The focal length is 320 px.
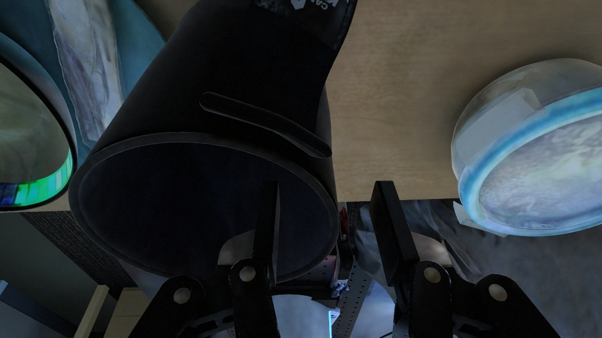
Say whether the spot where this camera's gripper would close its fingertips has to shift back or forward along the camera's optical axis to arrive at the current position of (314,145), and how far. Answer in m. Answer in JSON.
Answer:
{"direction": "back", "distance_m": 0.054}

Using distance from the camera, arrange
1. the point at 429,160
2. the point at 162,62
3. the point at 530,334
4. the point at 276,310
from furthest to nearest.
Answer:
1. the point at 276,310
2. the point at 429,160
3. the point at 162,62
4. the point at 530,334

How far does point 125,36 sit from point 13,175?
0.608 ft

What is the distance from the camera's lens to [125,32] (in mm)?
238

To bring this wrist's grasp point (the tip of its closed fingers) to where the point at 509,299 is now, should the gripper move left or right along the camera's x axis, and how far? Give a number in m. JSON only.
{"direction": "right", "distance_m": 0.050}

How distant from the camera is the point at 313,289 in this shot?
21.95 inches

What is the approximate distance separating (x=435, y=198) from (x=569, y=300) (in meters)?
0.190

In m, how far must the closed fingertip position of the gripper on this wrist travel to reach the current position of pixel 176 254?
0.087

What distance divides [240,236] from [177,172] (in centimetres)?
9.4

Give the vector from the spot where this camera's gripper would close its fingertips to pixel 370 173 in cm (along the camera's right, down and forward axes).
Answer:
(6.8, -0.4, 22.1)

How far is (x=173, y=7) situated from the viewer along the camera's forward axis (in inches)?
9.24

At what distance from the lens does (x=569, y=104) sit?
0.661 feet

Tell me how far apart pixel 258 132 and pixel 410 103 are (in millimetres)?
231

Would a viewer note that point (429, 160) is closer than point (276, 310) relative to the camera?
Yes

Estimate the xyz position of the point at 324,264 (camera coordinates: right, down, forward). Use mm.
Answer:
(38, 154, 514)

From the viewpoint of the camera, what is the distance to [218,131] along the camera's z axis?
9.7cm

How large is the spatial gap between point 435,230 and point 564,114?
243 mm

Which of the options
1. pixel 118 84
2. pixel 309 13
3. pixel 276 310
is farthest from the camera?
pixel 276 310

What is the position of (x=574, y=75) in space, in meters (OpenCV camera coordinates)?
(0.193, -0.066, 0.225)

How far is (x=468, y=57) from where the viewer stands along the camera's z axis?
262 mm

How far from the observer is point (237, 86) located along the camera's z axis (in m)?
0.106

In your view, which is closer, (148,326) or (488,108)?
(148,326)

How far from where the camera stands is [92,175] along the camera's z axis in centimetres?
12.2

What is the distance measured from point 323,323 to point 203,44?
525mm

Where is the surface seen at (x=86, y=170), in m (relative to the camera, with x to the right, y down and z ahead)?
(-0.068, 0.000, 0.102)

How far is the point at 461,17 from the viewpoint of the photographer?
0.785ft

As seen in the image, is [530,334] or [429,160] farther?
[429,160]
